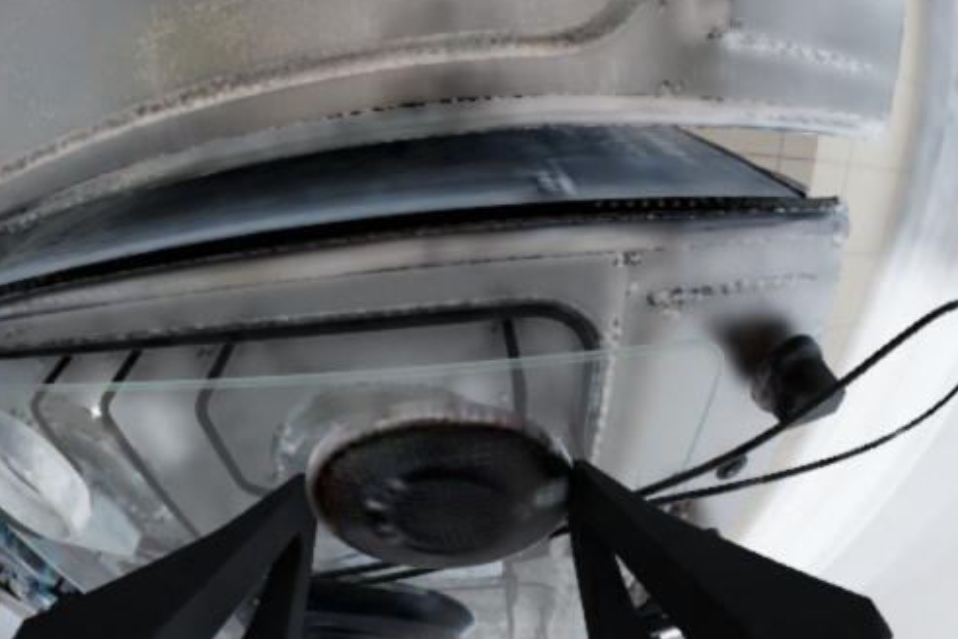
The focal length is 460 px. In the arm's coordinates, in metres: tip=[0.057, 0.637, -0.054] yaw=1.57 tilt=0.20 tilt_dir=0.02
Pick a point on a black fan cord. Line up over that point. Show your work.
Black fan cord: at (733, 454)
Spot straight below the gripper: (439, 418)
Gap right in the image ≈ 0.094 m
Gap up in the image ≈ -0.014 m
Image right, in the arm's axes = (cos(yaw), sin(yaw)) = (cos(1.57), sin(1.57)) = (0.001, 1.000)
Image up, in the arm's axes = (-sin(yaw), cos(yaw)) = (-1.000, 0.001)
Move = gap right * image right + gap up * image up = 0.094 * (0.001, 1.000) + (-0.014) * (-1.000, 0.001) = (0.014, 0.094) m
Goal = tip + move = (0.057, 0.637) + (0.014, 0.094) = (0.071, 0.731) m
Distance to move = sqrt(0.014^2 + 0.094^2) = 0.095 m
Already lined up (within 0.02 m)? 0.095 >= 0.02, so no
